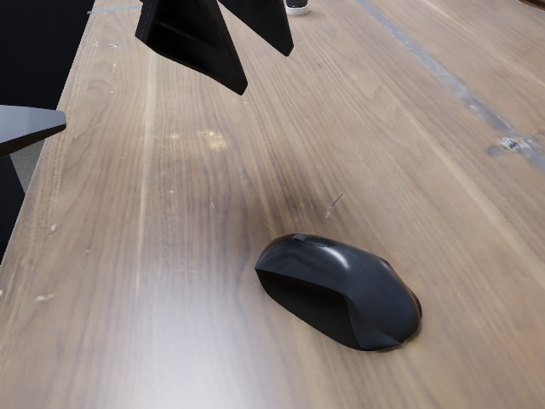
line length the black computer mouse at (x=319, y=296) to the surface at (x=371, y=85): 37.0 cm.
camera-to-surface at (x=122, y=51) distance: 80.9 cm.
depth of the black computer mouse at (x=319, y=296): 36.4 cm.
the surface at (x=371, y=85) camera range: 66.1 cm.
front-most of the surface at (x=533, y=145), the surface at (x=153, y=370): The surface at (x=153, y=370).
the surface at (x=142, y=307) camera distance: 38.8 cm.
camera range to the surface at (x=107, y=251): 44.0 cm.
